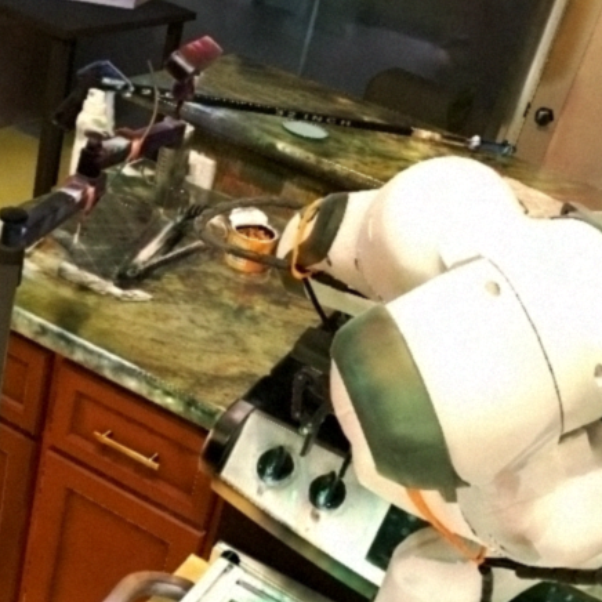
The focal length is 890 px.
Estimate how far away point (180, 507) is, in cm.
126.8
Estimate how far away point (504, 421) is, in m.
0.465
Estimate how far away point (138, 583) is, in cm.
102.3
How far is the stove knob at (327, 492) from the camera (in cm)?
112.4
